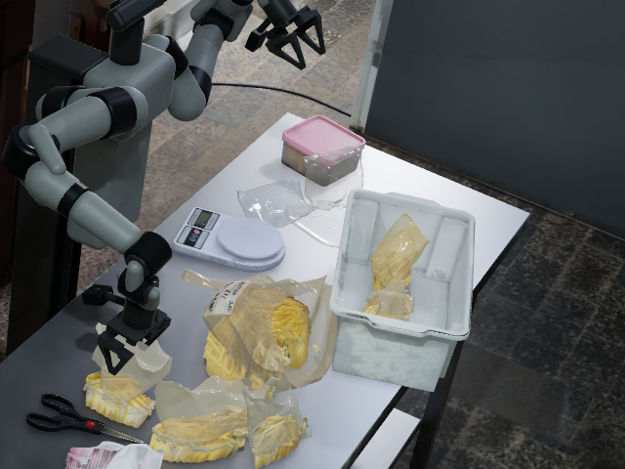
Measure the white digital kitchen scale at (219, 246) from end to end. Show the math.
True span ~ 22.6 cm
Endpoints: (181, 228), (285, 254)
Apparent span = sqrt((285 - 181)**2 + (254 - 228)**2) = 107 px
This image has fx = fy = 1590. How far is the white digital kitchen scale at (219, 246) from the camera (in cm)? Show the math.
Depth = focal length * true span / apparent span = 1590 * 22.6 / 107 = 335.8 cm
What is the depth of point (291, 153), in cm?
365.3
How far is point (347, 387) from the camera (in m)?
3.07
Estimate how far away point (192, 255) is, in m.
3.32
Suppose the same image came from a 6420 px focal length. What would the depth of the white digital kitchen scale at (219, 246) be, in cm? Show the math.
Depth = focal length * true span / apparent span = 6420 * 22.6 / 107 = 1356.0 cm
